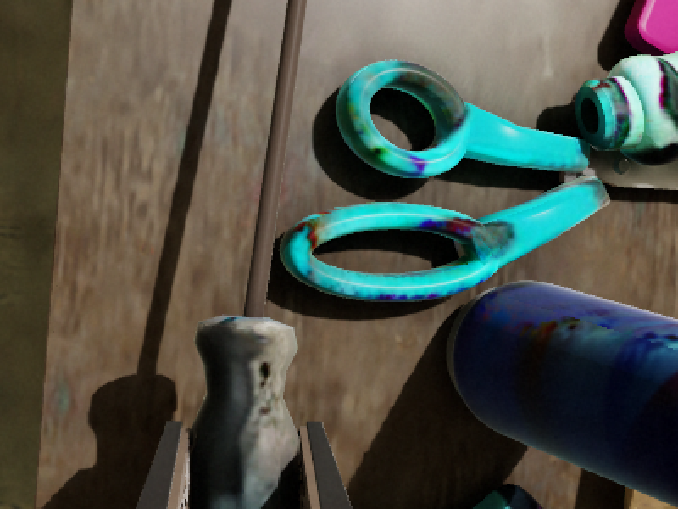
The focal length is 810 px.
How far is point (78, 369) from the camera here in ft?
0.816

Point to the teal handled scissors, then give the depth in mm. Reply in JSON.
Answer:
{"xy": [531, 146], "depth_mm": 274}

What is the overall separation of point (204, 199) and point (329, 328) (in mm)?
60

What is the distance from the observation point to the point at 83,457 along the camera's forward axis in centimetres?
25.1

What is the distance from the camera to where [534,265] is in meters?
0.296

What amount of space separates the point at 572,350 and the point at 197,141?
126 millimetres

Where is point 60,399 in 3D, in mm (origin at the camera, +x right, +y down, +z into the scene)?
(-87, 45, 247)

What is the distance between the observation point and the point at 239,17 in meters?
0.258

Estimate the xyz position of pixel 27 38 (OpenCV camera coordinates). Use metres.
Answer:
(-0.393, -0.273, 0.977)

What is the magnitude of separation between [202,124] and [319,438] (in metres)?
0.108

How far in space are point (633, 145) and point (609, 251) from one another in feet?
0.145

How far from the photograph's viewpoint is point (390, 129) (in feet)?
0.907

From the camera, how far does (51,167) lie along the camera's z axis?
99.6 cm

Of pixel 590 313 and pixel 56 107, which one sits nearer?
pixel 590 313

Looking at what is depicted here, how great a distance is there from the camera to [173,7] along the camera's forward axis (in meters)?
0.251

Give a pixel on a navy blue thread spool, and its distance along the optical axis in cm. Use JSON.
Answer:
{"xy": [616, 387], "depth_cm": 20.7}

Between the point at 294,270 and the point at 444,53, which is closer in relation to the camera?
the point at 294,270

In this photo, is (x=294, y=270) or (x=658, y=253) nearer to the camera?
(x=294, y=270)

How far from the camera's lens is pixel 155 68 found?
0.251m
